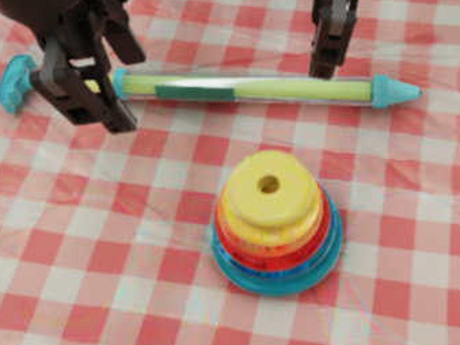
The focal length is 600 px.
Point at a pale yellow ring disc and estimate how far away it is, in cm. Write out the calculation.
Location: (253, 179)
Endpoints: (226, 190), (313, 190)
Span in the image = 313 - 226 = 87 px
Actual span ≈ 6.8 cm
Distance from the camera = focal length * actual span / span in the image = 600 * 6.8 / 87 = 46.9 cm
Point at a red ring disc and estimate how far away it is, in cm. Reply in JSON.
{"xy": [303, 250], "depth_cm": 48.9}
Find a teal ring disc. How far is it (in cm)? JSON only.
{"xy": [270, 292], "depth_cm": 50.5}
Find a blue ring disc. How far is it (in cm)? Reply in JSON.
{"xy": [253, 272], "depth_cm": 49.8}
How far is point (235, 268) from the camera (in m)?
0.506
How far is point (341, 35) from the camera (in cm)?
44.8
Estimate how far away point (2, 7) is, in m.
0.369
